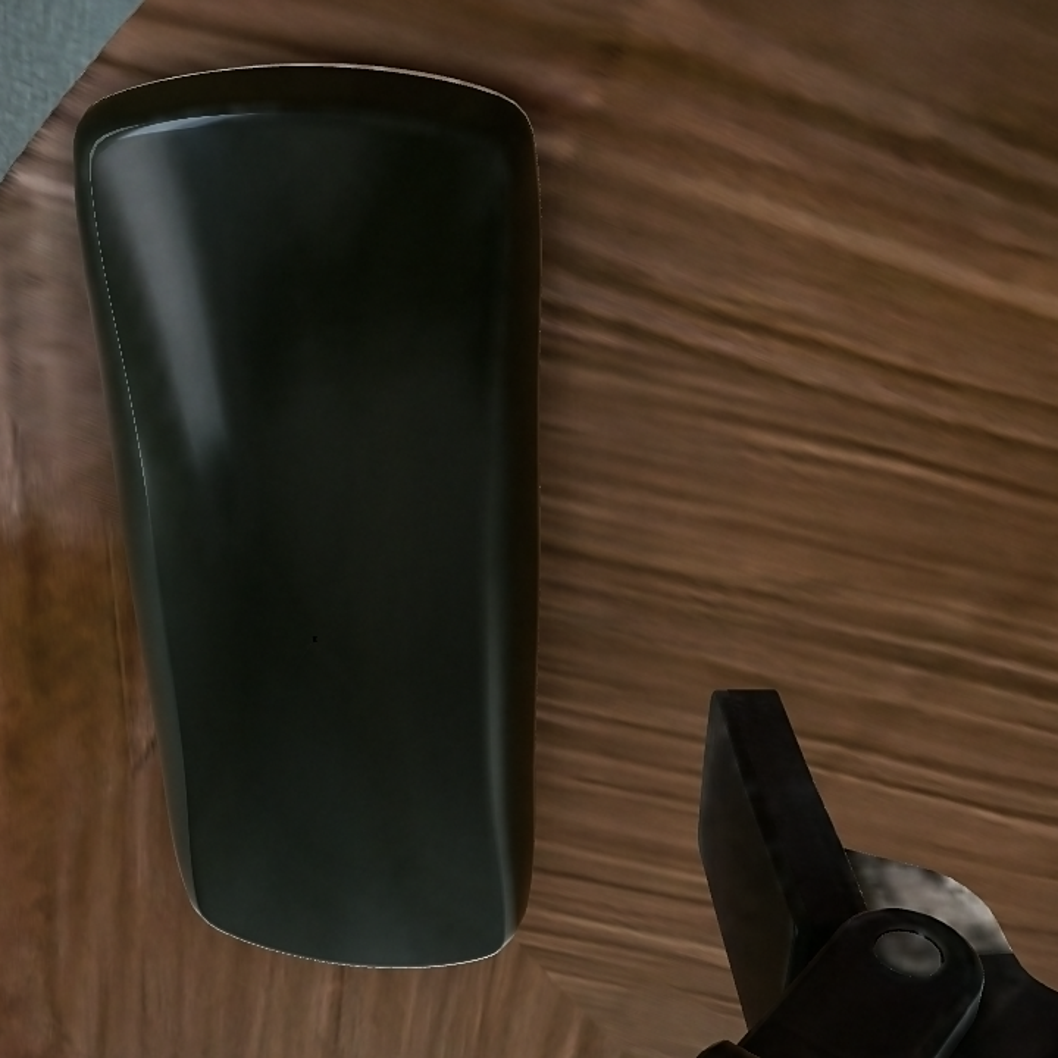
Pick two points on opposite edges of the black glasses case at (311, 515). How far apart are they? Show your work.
Real size ≈ 6.1 cm
Edge pixels: (120, 515), (540, 515)
Size in pixels = 540 − 120 = 420 px
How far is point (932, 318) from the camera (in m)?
0.23
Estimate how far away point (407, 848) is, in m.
0.25
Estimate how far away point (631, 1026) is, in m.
0.33
